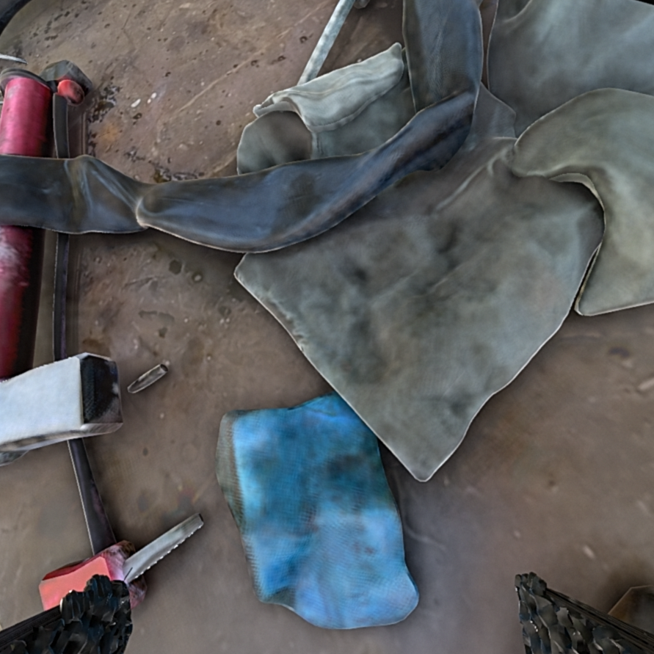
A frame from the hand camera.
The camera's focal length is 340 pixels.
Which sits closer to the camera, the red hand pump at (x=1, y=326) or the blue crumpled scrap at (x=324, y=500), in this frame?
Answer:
blue crumpled scrap
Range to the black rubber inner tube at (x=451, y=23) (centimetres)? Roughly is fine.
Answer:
13
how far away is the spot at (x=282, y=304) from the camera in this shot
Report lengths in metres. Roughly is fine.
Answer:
0.16
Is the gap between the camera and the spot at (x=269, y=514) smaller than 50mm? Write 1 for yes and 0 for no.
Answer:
0
